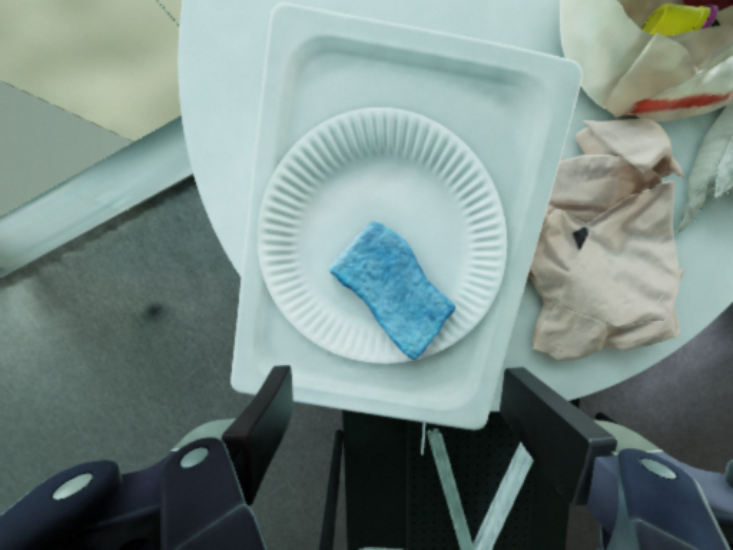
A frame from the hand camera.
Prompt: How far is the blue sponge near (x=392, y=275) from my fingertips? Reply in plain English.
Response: Distance from the fingertips to the blue sponge near (x=392, y=275): 10.6 cm.

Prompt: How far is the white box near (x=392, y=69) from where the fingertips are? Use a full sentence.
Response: The white box near (x=392, y=69) is located 24.1 cm from the end effector's fingertips.

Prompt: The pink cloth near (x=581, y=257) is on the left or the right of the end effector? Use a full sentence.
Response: The side of the gripper that the pink cloth near (x=581, y=257) is on is the right.

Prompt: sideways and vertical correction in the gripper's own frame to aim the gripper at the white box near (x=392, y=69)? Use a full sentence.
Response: The alignment correction needed for the white box near (x=392, y=69) in the gripper frame is 1.0 cm right and 20.9 cm up.

